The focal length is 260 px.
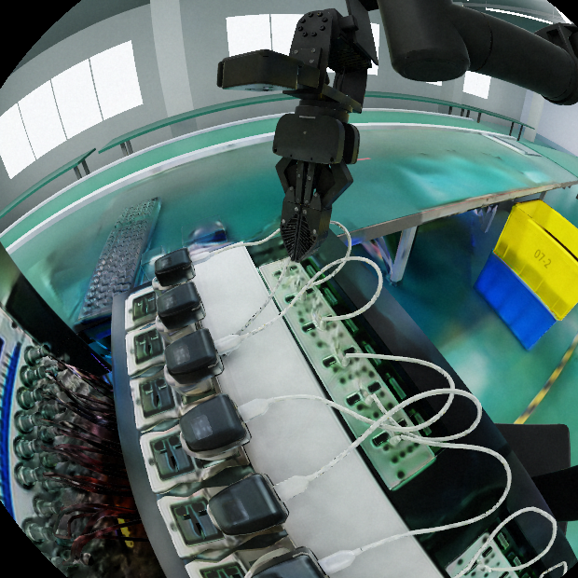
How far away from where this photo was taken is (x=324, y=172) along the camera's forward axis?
0.817 feet

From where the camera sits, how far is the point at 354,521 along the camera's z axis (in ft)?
0.515

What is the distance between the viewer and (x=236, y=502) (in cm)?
13.5

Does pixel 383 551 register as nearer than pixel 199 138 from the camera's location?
Yes

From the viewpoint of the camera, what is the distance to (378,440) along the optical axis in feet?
0.695

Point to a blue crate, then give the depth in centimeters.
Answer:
(525,305), 91.3 centimeters

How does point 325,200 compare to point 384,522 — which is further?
point 325,200

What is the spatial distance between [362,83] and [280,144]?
0.123 meters

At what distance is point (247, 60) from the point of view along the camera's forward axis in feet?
0.391

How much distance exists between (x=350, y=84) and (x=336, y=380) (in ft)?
1.107

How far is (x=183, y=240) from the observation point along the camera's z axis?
491 mm

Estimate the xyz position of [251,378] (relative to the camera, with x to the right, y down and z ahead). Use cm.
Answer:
(-4.1, 9.4, 26.3)

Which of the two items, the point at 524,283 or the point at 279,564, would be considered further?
the point at 524,283

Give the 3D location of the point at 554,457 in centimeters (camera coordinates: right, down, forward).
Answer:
(90.5, 59.3, 40.4)

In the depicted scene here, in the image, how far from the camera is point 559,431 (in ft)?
1.494

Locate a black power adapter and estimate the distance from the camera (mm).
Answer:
[259, 505], 134 mm

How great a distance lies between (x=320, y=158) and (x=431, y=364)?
0.226 meters

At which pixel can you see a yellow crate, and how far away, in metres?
(575, 261), 0.580 metres

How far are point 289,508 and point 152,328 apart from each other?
0.262 meters

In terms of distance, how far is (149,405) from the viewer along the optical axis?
0.774 ft
